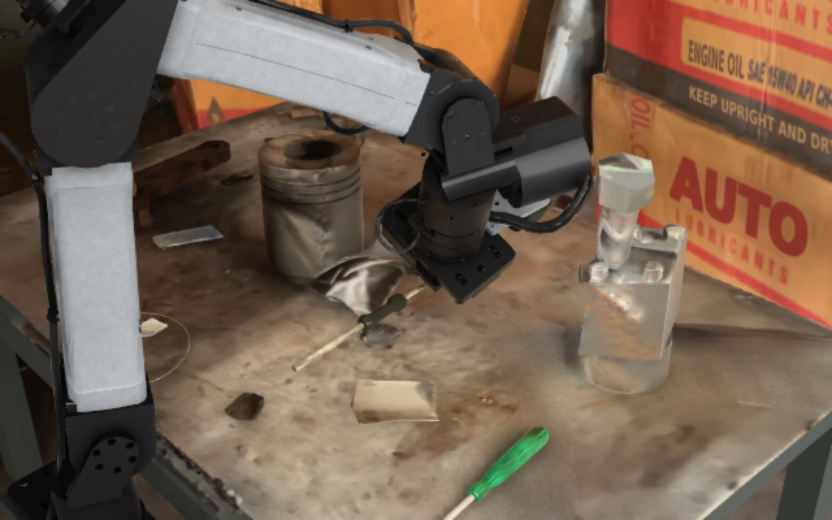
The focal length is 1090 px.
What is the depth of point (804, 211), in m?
1.483
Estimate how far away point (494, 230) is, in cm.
89.5
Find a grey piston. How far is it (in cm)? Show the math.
Pixel: (315, 169)
Edge pixels: (262, 205), (362, 202)
Size in the image = sqrt((362 - 262)**2 + (205 - 202)**2) = 100 px
Real size ~ 11.2 cm
Distance from the camera = focal length * real size / size in the image = 1090 * 11.2 / 100 = 122.1 cm
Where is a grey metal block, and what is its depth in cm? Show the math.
Pixel: (654, 269)
Edge pixels: (579, 267), (682, 279)
Size in the image = sqrt((682 - 579)**2 + (279 - 267)**2) = 104 px
Real size ~ 10.0 cm
Distance from the camera = focal length * real size / size in the image = 1090 * 10.0 / 104 = 104.8 cm
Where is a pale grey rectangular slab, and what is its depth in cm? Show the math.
Pixel: (161, 242)
Edge pixels: (153, 242), (218, 231)
Size in the image = sqrt((218 - 153)**2 + (242 - 231)**2) = 66 px
Real size ~ 7.8 cm
Distance from the camera = focal length * real size / size in the image = 1090 * 7.8 / 66 = 128.8 cm
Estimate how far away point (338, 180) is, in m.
1.190
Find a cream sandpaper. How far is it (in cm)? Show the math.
Pixel: (401, 402)
Edge pixels: (351, 402), (436, 402)
Size in the image = 436 - 351 = 85 px
Real size ~ 8.2 cm
Distance from the camera = focal length * real size / size in the image = 1090 * 8.2 / 85 = 105.2 cm
